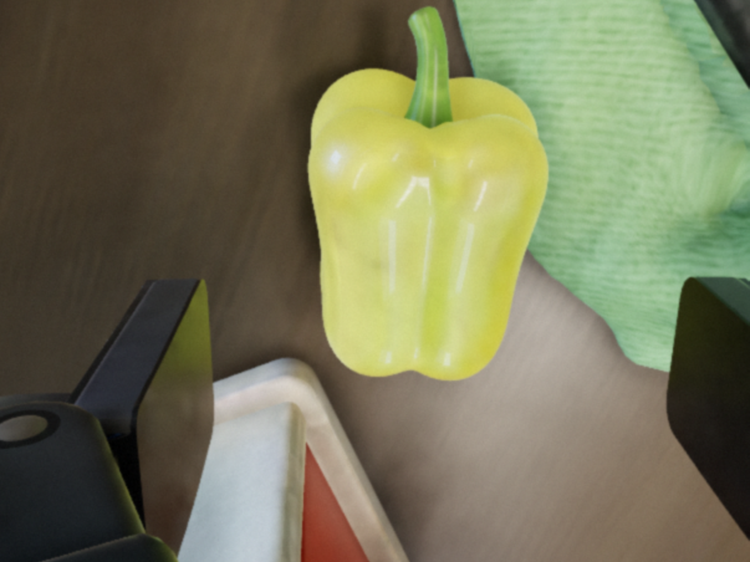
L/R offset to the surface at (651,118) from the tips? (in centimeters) Looks like 5.1 cm to the right.
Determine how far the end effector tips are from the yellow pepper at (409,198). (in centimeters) 3.4 cm from the fingertips.
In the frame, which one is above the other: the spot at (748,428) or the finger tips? The finger tips appear above the spot at (748,428) in the frame.
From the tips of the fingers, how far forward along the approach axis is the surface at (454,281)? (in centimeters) Close to 3.8 cm.
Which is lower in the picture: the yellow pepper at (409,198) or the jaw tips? In the picture, the jaw tips appear lower than the yellow pepper at (409,198).
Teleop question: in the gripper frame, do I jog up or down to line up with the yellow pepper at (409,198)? It's up in the gripper's frame.
